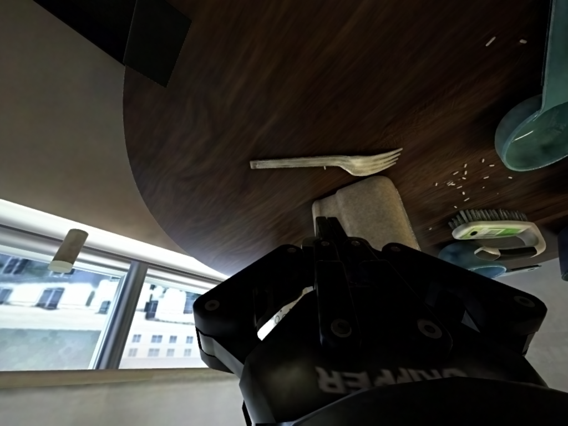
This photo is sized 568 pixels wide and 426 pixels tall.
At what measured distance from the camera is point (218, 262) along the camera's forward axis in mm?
444

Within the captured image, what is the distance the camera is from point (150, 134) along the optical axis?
0.208 m

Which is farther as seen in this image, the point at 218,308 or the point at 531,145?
the point at 531,145

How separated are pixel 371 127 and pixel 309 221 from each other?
15.8cm

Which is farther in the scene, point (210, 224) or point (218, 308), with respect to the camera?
point (210, 224)

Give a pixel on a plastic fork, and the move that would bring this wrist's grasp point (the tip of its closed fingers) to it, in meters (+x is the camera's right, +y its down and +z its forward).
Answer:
(368, 162), offset (0.050, -0.060, 0.054)

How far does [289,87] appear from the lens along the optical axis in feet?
0.585

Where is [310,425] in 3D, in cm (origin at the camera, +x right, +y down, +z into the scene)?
(0.4, 3.5, 3.9)

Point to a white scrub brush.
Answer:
(506, 222)

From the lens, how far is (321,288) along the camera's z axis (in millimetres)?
86

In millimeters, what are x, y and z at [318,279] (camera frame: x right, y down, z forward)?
(13, 26, 92)

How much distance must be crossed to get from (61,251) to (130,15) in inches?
38.64

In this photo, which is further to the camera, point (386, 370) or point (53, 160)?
point (53, 160)

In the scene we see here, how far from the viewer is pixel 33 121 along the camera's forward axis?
0.677 metres

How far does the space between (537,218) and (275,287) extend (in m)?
0.448

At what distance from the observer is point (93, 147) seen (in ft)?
2.531

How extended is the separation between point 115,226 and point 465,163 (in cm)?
85.6

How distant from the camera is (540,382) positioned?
62 mm

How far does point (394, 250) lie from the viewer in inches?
4.64
